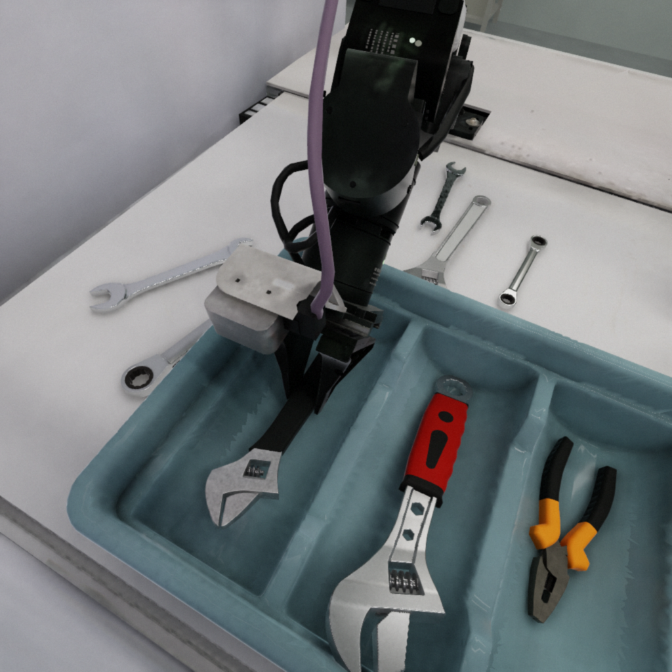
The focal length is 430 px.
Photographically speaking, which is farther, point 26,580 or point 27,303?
point 27,303

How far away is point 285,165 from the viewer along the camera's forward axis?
25.12 inches

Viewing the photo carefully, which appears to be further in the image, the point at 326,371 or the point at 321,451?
the point at 321,451

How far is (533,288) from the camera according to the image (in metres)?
0.52

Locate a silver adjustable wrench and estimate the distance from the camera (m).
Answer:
[451,242], 0.543 m

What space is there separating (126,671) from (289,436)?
16.5cm

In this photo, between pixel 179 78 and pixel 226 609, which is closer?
pixel 226 609

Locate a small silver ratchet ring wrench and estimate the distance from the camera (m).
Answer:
[520,275], 0.519 m

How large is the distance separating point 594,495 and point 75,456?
1.435 feet

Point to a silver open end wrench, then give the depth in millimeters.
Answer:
[110, 306], 456 millimeters

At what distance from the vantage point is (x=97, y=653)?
0.661 ft

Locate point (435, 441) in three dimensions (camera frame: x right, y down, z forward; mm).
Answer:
(80, 85, 349)

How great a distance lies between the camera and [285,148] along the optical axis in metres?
0.67

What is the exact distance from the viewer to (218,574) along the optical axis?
27.0 cm

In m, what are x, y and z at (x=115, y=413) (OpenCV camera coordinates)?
(-0.200, 0.070, 0.393)

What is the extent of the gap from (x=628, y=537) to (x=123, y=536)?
0.36 m

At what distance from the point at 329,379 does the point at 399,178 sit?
159 millimetres

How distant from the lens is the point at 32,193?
0.50m

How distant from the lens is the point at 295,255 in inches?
10.89

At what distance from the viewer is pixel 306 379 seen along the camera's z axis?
1.235 ft
